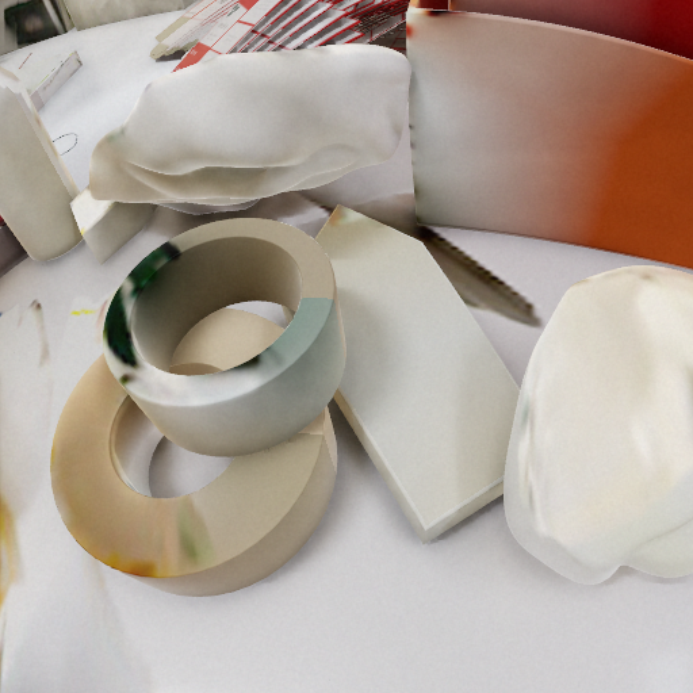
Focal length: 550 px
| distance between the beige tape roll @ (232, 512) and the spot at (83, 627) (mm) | 117 |
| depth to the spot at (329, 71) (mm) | 232 |
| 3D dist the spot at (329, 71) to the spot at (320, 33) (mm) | 284 |
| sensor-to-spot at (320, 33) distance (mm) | 459 |
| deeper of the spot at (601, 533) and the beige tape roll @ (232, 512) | beige tape roll @ (232, 512) |
